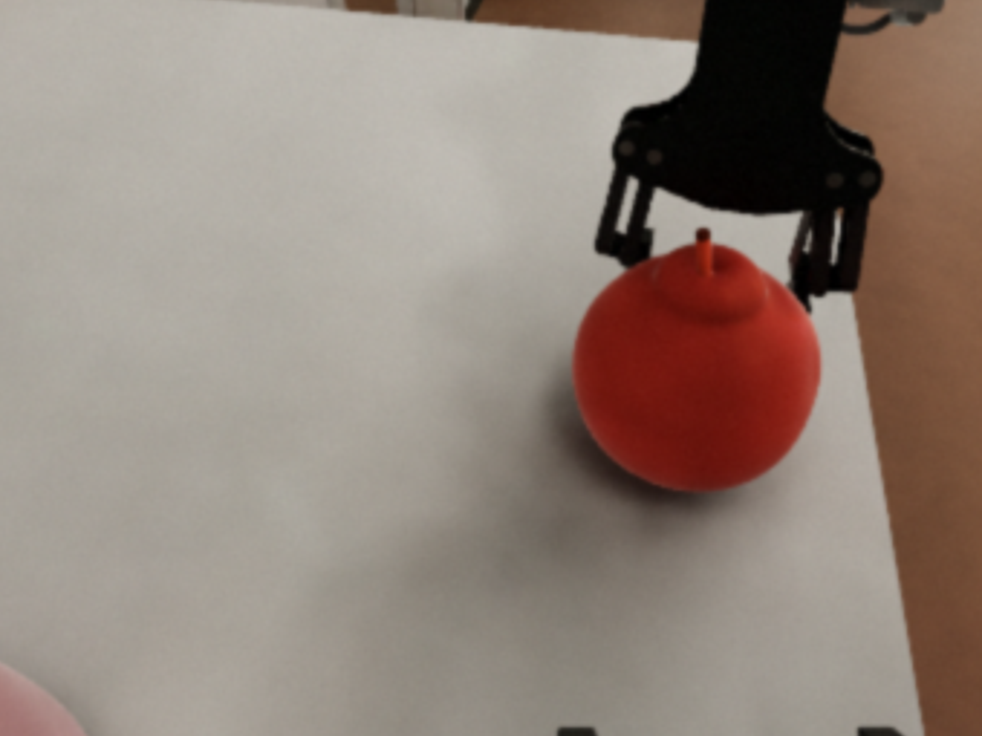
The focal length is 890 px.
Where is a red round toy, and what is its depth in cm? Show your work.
Location: (674, 356)
Endpoints: (609, 284), (782, 456)
Span in the image = sqrt((782 - 609)**2 + (456 - 284)**2) = 244 px
Real span ~ 7.8 cm
Distance = focal length * real span / span in the image = 890 * 7.8 / 244 = 28.5 cm
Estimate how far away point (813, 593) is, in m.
0.281
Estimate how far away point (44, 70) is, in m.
0.550
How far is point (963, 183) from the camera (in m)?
1.753
